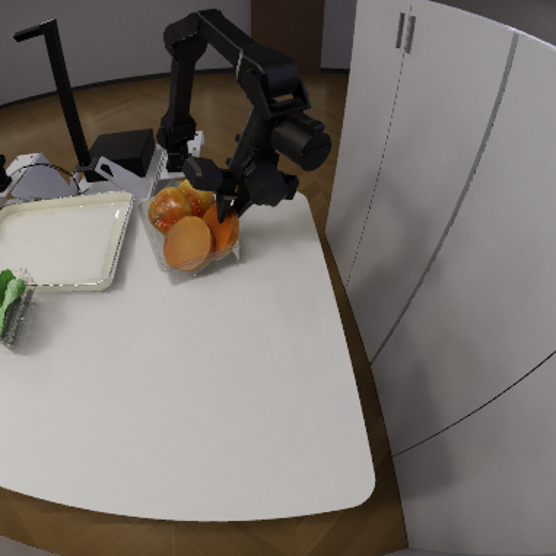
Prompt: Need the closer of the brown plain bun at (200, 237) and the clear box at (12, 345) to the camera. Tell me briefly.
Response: That's the clear box.

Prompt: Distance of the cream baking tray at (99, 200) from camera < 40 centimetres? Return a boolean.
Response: False

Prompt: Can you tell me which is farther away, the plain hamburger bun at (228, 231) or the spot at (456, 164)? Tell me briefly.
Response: I'd go with the spot at (456, 164).

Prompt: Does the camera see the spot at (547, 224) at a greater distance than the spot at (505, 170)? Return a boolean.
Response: False

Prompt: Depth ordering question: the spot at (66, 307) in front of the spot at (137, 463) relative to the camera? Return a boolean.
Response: False

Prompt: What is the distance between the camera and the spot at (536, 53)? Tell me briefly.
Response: The spot at (536, 53) sits about 35.2 centimetres away.

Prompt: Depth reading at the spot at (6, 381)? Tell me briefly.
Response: The camera is 38.8 centimetres from the spot at (6, 381).

